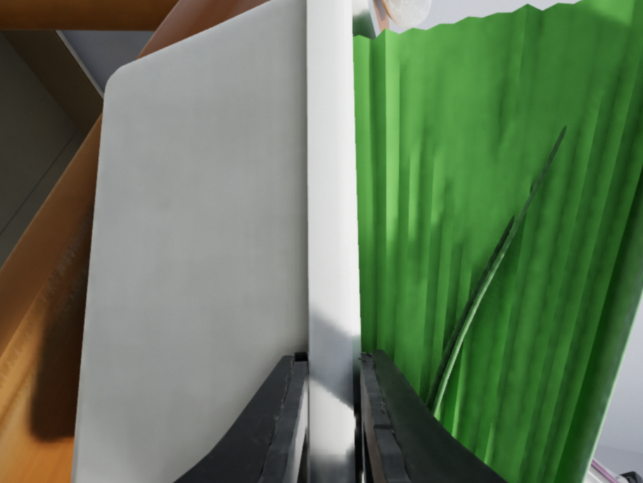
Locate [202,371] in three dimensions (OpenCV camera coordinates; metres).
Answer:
(-0.029, 0.031, 0.115)

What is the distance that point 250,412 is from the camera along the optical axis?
72mm

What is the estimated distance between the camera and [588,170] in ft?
0.376

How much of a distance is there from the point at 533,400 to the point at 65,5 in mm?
613

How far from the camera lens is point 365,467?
0.281 ft

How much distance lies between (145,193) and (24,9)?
567mm

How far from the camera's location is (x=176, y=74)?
0.135 meters

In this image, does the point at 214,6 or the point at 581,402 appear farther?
the point at 214,6

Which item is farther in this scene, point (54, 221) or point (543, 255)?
point (54, 221)

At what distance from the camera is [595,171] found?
115mm

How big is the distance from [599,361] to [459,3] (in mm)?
653

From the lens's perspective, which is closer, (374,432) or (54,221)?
(374,432)

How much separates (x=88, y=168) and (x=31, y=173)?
96.7cm

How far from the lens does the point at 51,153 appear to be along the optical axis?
102.2 centimetres

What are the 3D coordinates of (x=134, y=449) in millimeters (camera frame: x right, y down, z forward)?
(-46, 51, 118)

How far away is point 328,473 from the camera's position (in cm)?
8.6

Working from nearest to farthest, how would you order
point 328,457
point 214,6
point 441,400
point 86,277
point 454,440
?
point 454,440 → point 328,457 → point 441,400 → point 86,277 → point 214,6

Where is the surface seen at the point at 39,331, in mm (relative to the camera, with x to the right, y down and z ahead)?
(-84, 27, 143)

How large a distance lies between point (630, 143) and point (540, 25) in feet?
0.128

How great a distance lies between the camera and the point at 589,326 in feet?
0.352

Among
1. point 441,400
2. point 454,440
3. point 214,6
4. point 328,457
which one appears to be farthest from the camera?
point 214,6

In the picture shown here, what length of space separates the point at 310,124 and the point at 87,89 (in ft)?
3.344

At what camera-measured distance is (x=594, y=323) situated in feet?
0.351
